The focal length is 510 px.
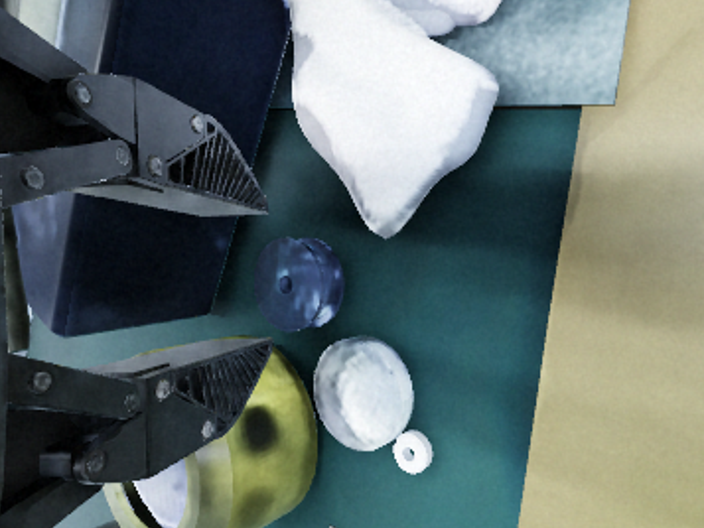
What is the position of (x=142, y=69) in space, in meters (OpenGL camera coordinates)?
(-0.068, 0.067, -0.193)

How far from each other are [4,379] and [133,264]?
15.4 cm

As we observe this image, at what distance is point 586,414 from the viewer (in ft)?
0.51

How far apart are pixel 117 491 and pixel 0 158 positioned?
0.19m

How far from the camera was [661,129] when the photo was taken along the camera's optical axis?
0.451ft

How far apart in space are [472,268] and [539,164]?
44 mm

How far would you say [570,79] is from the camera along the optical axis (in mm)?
152

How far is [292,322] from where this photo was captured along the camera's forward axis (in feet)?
0.74

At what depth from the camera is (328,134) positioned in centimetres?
20.7

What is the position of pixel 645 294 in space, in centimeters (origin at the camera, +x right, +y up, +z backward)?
(9.0, -0.9, -14.1)

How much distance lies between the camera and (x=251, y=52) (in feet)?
0.71

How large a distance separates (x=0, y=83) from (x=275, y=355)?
15.5 cm

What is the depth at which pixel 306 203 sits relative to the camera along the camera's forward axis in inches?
9.36

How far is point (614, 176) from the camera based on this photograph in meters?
0.15

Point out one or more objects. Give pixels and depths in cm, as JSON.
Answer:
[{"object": "small dark blue spool", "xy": [300, 286], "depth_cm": 22.1}, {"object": "small white round cap", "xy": [367, 398], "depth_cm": 20.6}, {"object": "white glove", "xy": [407, 111], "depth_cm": 17.3}]

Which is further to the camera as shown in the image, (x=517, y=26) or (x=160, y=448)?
(x=517, y=26)
